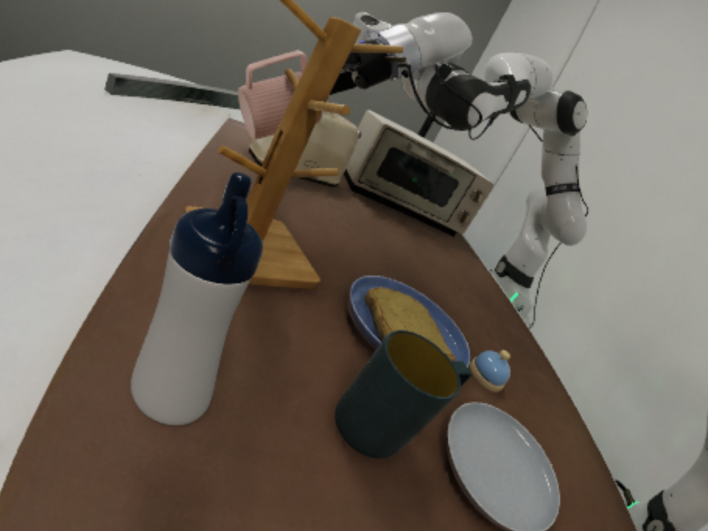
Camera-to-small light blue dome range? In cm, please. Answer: 52.7 cm
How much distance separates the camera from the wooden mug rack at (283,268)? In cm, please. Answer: 52.4 cm
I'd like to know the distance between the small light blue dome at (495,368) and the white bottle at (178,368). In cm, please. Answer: 45.1 cm
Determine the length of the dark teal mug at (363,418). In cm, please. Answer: 12.4 cm
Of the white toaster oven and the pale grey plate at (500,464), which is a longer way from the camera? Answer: The white toaster oven
